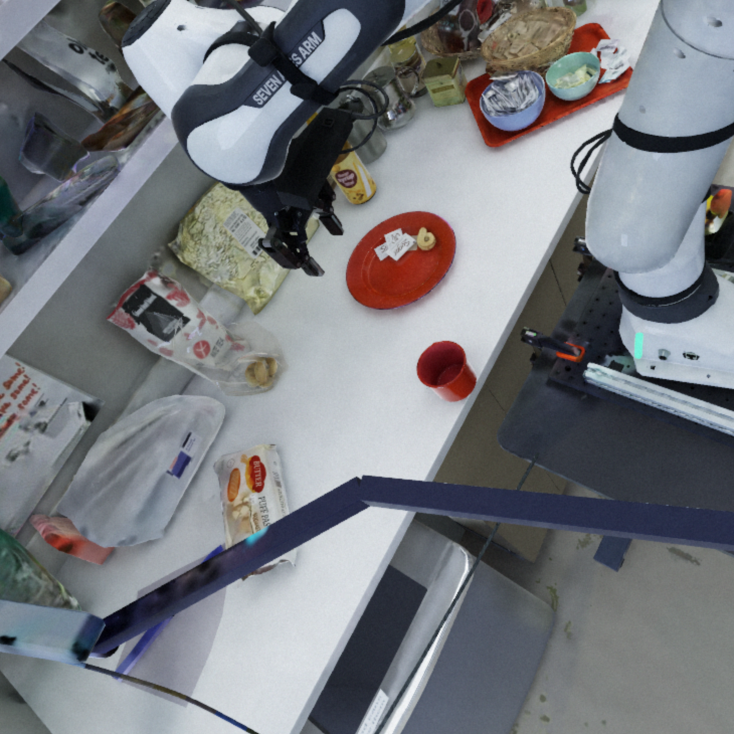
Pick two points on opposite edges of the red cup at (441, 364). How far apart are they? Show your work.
Physical size ≈ 11.3 cm
Opposite edges: (425, 348), (470, 393)
Apparent size = √((470 - 425)² + (393 - 348)²) = 64 px
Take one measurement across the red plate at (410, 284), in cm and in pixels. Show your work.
Physical size ≈ 25.9 cm
Opposite edges: (358, 302), (443, 218)
Apparent size = √((443 - 358)² + (302 - 218)²) = 120 px
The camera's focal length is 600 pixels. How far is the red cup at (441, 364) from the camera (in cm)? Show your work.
Distance = focal length · physical size / apparent size = 600 · 11.3 / 64 = 105.9 cm
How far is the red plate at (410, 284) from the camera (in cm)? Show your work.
Distance = focal length · physical size / apparent size = 600 · 25.9 / 120 = 129.5 cm
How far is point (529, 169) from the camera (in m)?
1.31
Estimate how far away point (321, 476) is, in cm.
112.0
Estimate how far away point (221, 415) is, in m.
1.24
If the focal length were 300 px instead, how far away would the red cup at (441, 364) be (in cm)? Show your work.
Distance = focal length · physical size / apparent size = 300 · 11.3 / 64 = 53.0 cm
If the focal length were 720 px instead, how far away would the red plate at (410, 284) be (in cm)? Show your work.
Distance = focal length · physical size / apparent size = 720 · 25.9 / 120 = 155.4 cm
